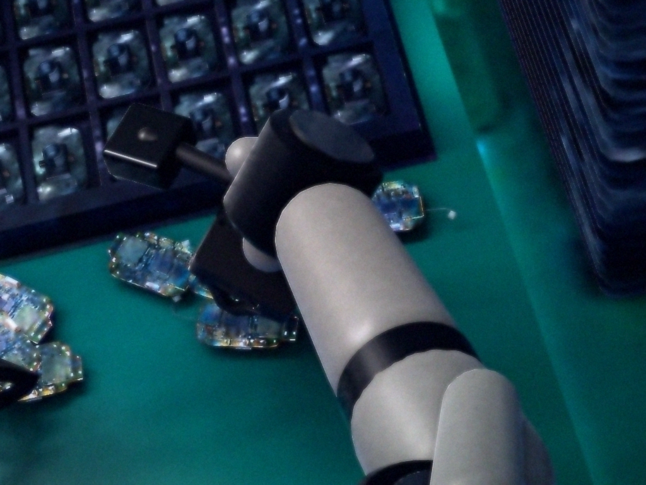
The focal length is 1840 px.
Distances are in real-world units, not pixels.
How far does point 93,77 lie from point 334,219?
0.51m

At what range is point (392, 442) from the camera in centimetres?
74.0

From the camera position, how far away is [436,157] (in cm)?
126.6

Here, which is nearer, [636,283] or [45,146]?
[636,283]

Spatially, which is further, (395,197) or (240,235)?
(395,197)

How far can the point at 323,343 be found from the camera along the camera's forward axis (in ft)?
2.66

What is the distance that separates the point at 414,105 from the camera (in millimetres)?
1296

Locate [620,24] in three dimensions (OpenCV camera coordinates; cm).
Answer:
(15.5, -11.3, 95.8)

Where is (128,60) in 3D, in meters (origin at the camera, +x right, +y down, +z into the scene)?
(-0.139, -0.130, 1.320)

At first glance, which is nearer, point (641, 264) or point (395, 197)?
point (641, 264)

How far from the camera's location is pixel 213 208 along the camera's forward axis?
126.8 cm

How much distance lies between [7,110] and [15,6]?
3.85 inches

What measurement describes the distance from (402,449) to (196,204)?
553 mm

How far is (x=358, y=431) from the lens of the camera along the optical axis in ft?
2.51

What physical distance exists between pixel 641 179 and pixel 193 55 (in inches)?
14.75

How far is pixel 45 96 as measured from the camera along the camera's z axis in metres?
1.31

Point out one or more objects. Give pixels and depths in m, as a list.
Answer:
- electronic component (62,169): 1.270 m

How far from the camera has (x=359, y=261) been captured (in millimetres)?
822
